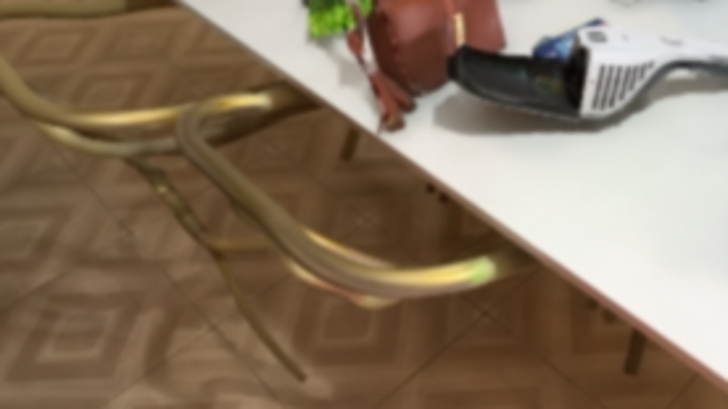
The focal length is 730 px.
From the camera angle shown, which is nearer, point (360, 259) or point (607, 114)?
point (607, 114)

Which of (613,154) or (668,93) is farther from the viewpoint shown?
(668,93)

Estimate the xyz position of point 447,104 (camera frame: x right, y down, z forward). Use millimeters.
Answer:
(111, -131, 956)

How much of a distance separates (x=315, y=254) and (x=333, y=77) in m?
0.33

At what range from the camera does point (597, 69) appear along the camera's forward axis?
811 millimetres

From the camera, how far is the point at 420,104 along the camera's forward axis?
0.97 metres

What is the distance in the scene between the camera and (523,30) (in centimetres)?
104.1

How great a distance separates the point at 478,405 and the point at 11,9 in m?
1.11

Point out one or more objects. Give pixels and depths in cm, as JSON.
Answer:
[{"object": "brown leather handbag", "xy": [420, 17], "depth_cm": 93.4}]

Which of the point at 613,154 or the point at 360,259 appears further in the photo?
the point at 360,259

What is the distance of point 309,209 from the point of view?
197.5cm

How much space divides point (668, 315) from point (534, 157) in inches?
10.54

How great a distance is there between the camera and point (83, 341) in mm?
1832

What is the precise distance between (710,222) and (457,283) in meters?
0.28

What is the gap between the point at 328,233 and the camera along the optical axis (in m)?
1.90

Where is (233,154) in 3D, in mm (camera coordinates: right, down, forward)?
(-346, -143, 2207)

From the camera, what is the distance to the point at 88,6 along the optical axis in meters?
1.54

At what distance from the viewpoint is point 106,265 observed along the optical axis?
2.00 m
